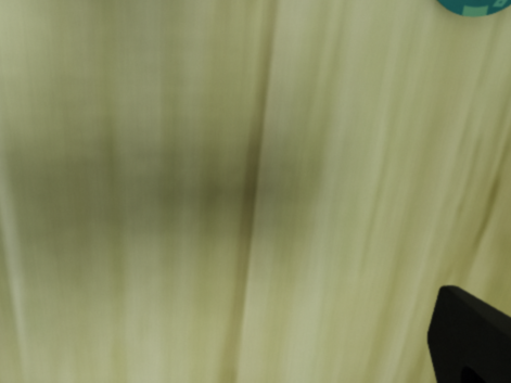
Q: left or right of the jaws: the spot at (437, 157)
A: Right
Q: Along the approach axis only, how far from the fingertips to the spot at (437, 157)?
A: 12.9 cm
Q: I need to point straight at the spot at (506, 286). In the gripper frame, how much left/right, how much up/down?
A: Right 14.2 cm, then down 10.7 cm
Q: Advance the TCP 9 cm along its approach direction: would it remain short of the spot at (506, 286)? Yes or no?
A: Yes
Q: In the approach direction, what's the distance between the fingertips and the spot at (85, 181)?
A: 12.7 cm
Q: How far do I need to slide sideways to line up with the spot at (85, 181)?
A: Left 5.1 cm
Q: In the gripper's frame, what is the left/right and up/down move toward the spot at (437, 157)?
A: Right 9.6 cm, then down 3.7 cm
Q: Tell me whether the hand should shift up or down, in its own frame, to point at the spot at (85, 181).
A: Down
